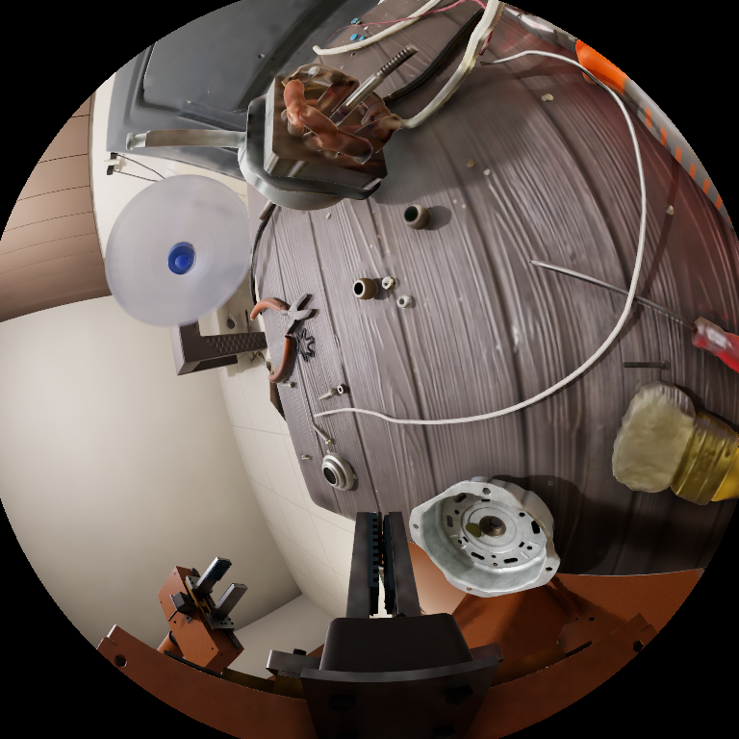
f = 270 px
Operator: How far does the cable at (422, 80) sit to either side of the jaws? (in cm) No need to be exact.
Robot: right 3 cm
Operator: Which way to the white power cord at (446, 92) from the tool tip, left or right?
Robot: right
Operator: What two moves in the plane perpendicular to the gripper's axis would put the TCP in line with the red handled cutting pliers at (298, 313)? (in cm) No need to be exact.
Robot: left 7 cm, up 10 cm
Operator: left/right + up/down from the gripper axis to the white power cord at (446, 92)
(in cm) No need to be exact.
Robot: right 4 cm, up 24 cm
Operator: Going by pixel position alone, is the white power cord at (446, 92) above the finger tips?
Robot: yes
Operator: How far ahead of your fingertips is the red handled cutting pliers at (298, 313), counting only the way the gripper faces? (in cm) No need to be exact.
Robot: ~15 cm
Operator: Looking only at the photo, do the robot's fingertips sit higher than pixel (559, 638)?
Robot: yes
